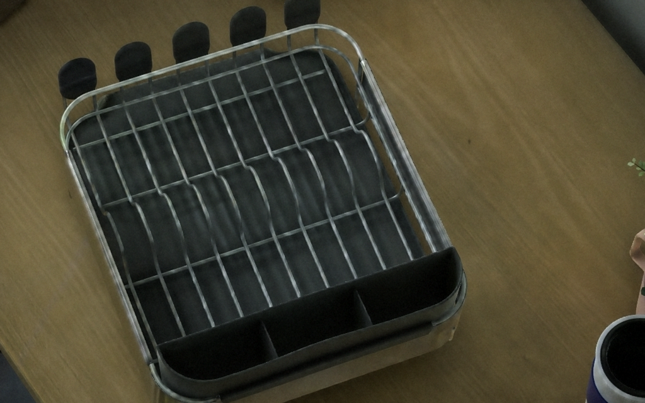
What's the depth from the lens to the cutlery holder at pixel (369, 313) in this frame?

Approximately 2.41 m.

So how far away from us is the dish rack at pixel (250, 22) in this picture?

Approximately 2.51 m.

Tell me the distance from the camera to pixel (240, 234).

Approximately 2.47 m.

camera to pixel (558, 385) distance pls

Approximately 2.48 m.

